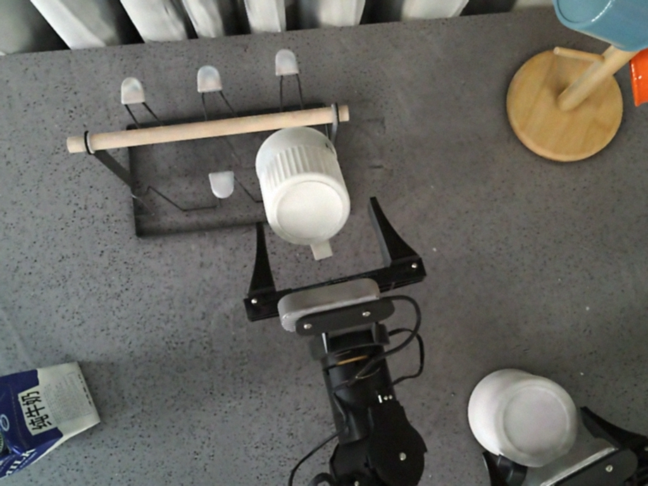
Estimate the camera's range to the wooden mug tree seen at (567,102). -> 30.8 in.
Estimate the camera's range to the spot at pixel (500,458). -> 29.4 in.
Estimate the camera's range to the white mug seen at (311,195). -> 24.8 in.
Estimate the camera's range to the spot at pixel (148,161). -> 31.4 in.
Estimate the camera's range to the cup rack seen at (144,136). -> 24.4 in.
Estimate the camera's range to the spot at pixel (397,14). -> 34.4 in.
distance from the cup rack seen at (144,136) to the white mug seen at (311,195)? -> 6.1 in.
